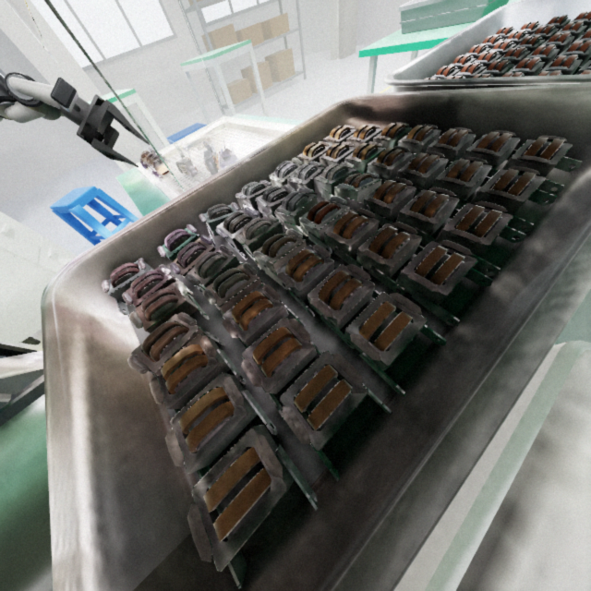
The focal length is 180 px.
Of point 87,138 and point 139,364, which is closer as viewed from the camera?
point 139,364

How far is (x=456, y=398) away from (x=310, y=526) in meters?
0.09

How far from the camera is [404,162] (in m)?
0.22

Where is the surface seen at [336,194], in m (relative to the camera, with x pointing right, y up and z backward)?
(0.051, 0.124, -0.220)

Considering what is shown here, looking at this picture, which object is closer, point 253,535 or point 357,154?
point 253,535

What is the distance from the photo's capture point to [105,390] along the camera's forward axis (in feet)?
0.44

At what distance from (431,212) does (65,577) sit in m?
0.30

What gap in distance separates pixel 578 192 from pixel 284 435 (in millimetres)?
319

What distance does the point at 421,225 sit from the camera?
170mm

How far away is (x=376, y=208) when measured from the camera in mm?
193

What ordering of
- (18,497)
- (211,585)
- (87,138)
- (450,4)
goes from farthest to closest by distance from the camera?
1. (450,4)
2. (87,138)
3. (18,497)
4. (211,585)

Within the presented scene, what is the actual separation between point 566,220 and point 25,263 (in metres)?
2.06

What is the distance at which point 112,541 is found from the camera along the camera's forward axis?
0.08m

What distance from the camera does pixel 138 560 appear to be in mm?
83

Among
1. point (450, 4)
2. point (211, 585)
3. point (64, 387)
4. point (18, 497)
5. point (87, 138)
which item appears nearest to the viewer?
point (211, 585)

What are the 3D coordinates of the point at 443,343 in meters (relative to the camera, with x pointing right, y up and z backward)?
(0.105, -0.034, -0.126)

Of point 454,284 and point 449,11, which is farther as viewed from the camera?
point 449,11

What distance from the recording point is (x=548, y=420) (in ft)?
0.25

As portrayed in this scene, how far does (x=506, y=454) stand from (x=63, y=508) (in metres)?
0.20

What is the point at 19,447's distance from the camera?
176 mm

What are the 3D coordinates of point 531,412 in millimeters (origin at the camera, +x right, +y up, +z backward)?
(107, -53, -81)

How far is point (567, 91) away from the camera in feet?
0.58

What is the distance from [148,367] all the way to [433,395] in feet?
0.61
